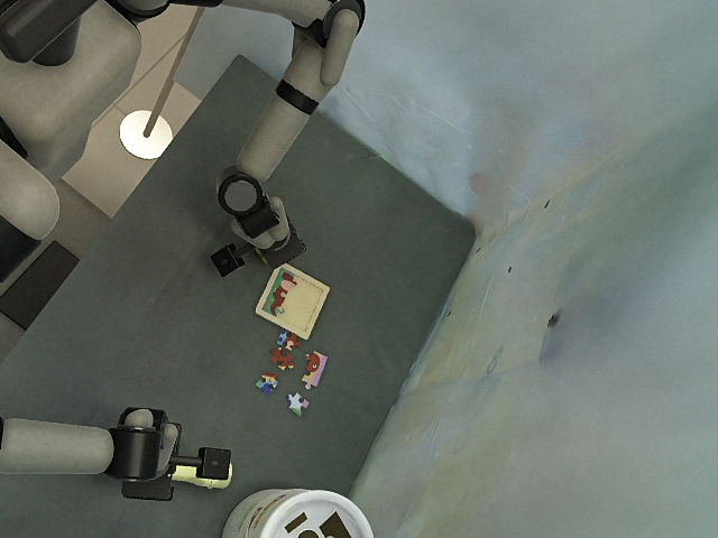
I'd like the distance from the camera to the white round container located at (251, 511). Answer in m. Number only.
1.25
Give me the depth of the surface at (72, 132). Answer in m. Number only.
0.96
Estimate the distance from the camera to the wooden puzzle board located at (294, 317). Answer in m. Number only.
1.46
